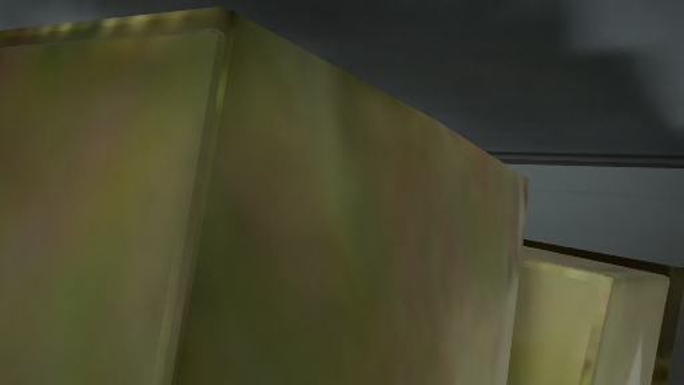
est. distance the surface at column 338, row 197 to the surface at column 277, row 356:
2 centimeters
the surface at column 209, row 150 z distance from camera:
6 centimeters
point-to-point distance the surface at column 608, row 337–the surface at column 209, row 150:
15 centimeters
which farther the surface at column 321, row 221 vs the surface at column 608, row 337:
the surface at column 608, row 337
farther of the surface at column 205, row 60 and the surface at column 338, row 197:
the surface at column 338, row 197
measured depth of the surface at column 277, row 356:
7 centimeters
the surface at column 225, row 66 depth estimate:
6 centimeters
